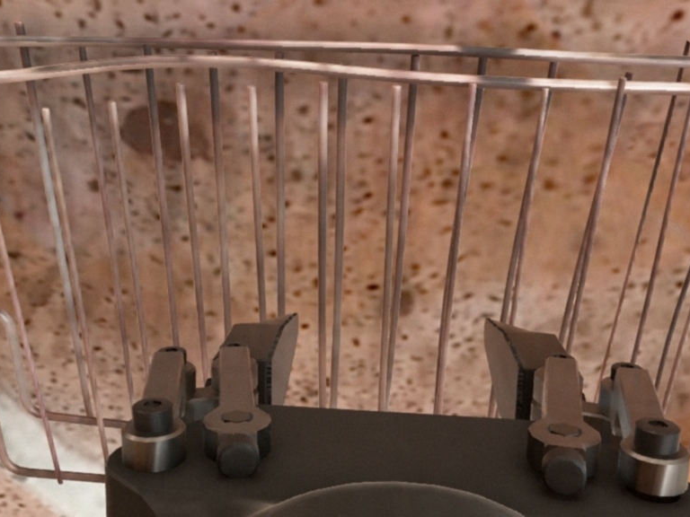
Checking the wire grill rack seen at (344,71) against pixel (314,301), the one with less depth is the wire grill rack seen at (344,71).
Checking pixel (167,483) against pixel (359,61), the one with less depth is pixel (167,483).
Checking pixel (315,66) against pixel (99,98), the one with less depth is pixel (315,66).
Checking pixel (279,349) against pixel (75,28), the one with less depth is pixel (279,349).
